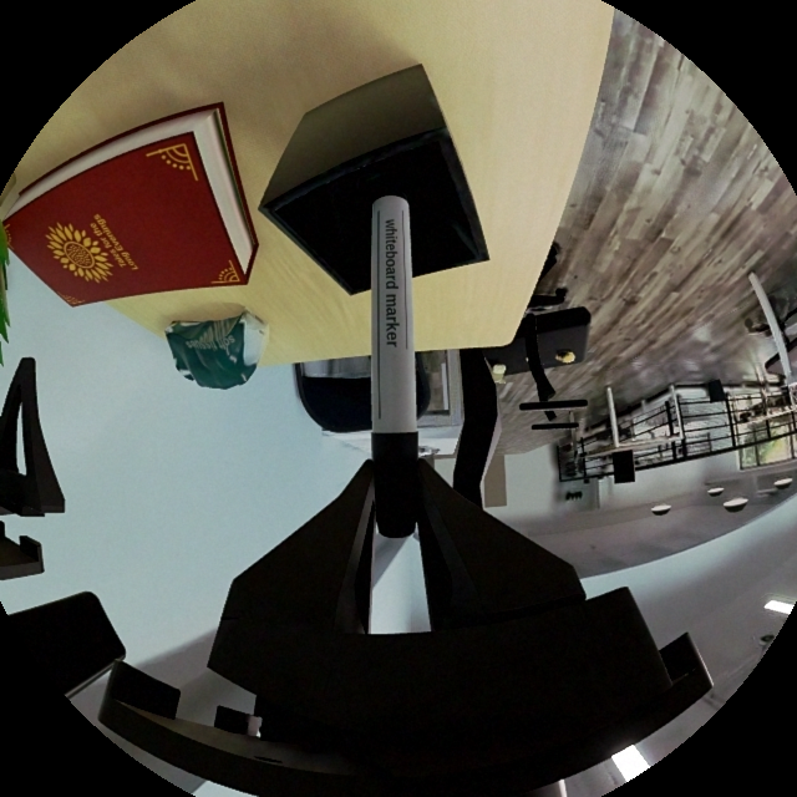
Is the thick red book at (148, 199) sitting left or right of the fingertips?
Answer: My answer: left.
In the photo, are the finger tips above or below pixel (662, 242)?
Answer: The finger tips appear below pixel (662, 242) in the photo.
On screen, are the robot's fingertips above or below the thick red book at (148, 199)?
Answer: The robot's fingertips appear below the thick red book at (148, 199) in the 2D image.
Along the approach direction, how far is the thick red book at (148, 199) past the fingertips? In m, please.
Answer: 0.110 meters forward.
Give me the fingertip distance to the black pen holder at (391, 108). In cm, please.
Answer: roughly 16.4 centimeters
